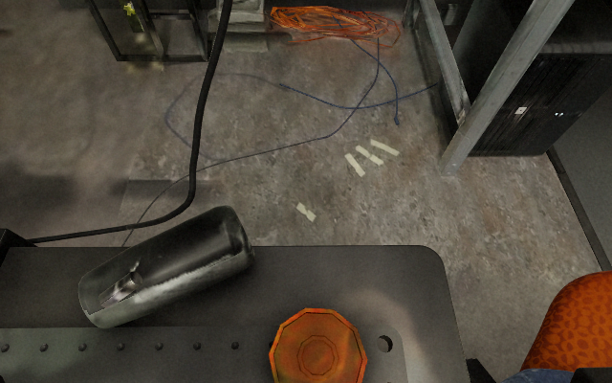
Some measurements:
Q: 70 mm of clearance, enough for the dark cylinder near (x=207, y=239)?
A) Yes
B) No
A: A)
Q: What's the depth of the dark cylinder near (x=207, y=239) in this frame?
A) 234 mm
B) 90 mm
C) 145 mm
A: A)
